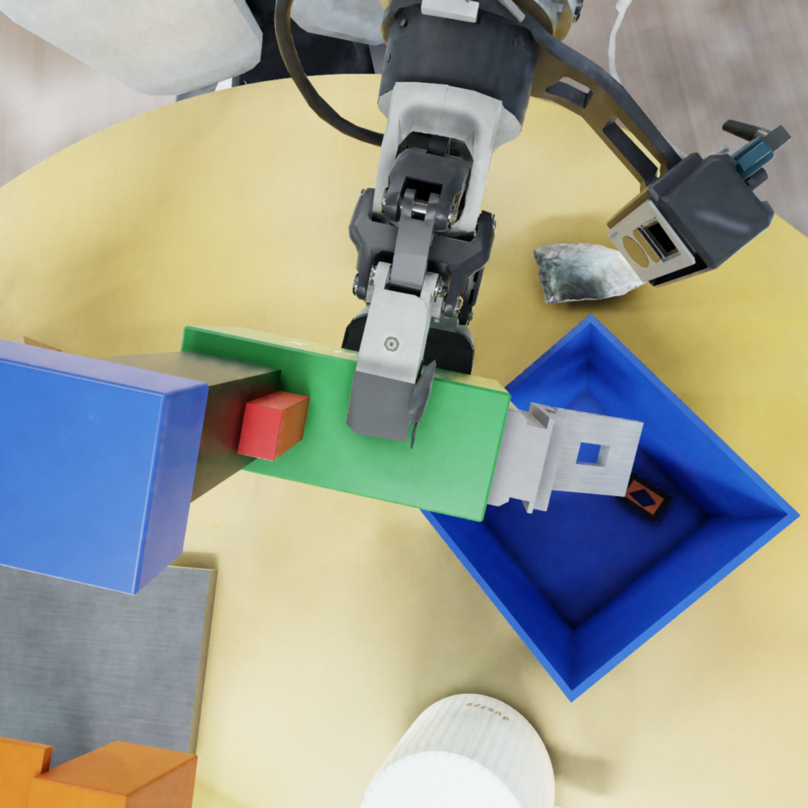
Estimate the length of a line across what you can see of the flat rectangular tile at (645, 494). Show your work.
Actual size ≈ 1.8 cm
Edge pixels: (634, 510), (652, 484)
Size in pixels = √((652 − 634)² + (510 − 484)²) = 32 px
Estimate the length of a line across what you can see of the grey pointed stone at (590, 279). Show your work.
Actual size ≈ 3.4 cm
Edge pixels: (587, 243), (592, 299)
Size in pixels = √((592 − 587)² + (299 − 243)²) = 56 px
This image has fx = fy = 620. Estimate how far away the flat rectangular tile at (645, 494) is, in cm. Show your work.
Depth = focal length × actual size / size in pixels = 620 × 1.8 / 32 = 34.9 cm
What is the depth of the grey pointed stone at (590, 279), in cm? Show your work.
Depth = focal length × actual size / size in pixels = 620 × 3.4 / 56 = 37.6 cm
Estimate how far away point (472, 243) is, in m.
0.213
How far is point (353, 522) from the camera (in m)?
0.409
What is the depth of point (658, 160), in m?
0.240
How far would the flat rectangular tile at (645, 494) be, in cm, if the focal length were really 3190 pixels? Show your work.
Depth = focal length × actual size / size in pixels = 3190 × 1.8 / 32 = 179.4 cm
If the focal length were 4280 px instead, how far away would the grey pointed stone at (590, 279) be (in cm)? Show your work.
Depth = focal length × actual size / size in pixels = 4280 × 3.4 / 56 = 259.9 cm
